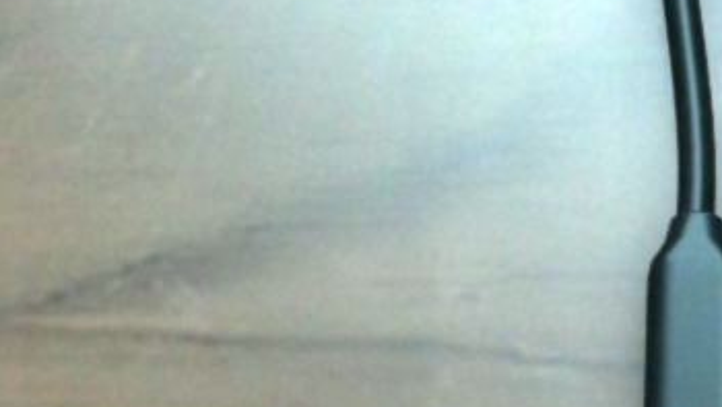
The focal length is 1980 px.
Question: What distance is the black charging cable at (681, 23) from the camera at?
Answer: 24.0 centimeters

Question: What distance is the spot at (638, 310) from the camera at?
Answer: 23.1 centimeters

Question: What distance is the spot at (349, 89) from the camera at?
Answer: 24.9 centimeters

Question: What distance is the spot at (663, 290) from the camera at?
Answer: 22.4 centimeters

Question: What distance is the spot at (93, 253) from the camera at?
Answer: 24.4 centimeters

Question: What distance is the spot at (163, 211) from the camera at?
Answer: 24.5 centimeters

